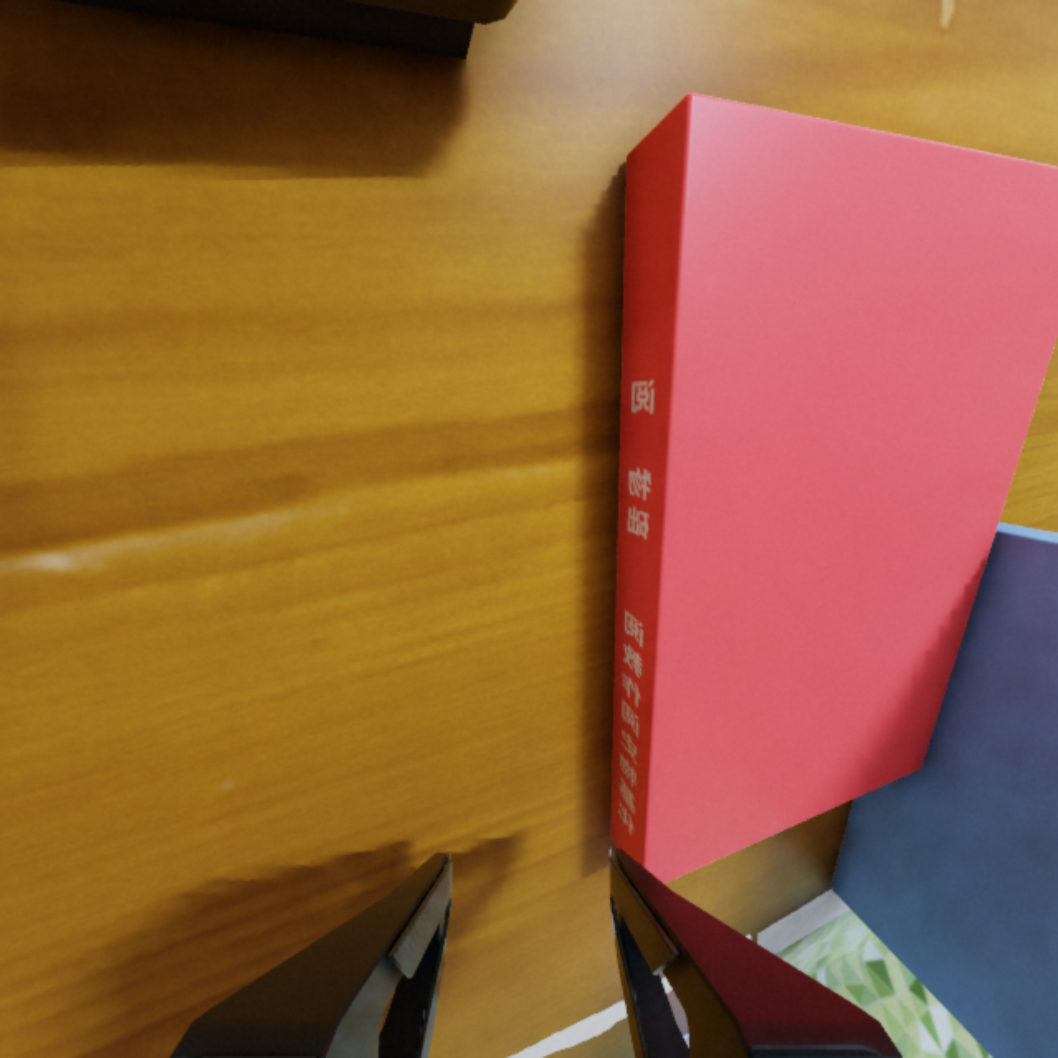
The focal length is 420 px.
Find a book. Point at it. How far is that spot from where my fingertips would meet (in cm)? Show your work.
Where the fingertips would meet: pixel (532, 879), depth ~ 12.5 cm
Book: pixel (815, 271), depth ~ 10.6 cm
Ahead = object depth - fingertip depth = 10.6 - 12.5 = -1.9 cm
Right of the fingertips ~ 7.2 cm
Down from the fingertips ~ -17.1 cm
Straight-line distance = sqrt(ahead**2 + right**2 + down**2) = sqrt((-1.9)**2 + 7.2**2 + (-17.1)**2) = 18.7 cm
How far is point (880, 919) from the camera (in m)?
0.235
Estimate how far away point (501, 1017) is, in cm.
19.4
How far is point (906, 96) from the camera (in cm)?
12.8
